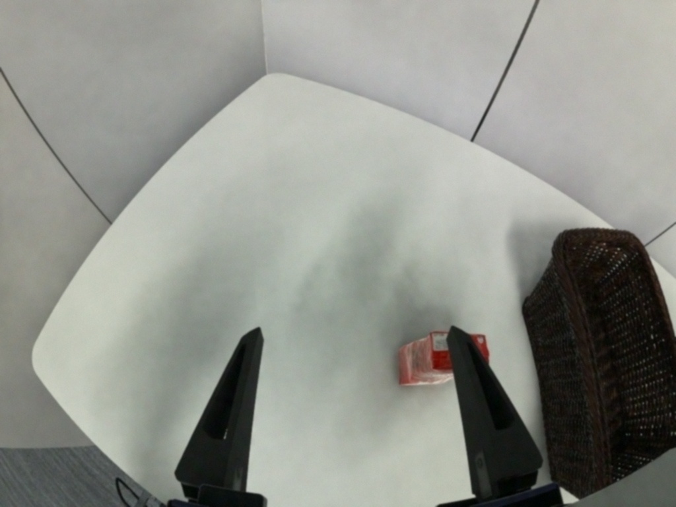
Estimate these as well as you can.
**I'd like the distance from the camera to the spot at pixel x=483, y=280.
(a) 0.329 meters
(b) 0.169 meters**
(a) 0.329 meters

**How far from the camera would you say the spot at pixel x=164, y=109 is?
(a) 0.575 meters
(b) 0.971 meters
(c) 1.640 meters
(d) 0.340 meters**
(d) 0.340 meters

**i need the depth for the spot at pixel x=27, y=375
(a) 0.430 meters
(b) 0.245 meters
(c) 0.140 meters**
(b) 0.245 meters

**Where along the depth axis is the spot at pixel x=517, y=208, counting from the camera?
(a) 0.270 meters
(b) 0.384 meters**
(b) 0.384 meters

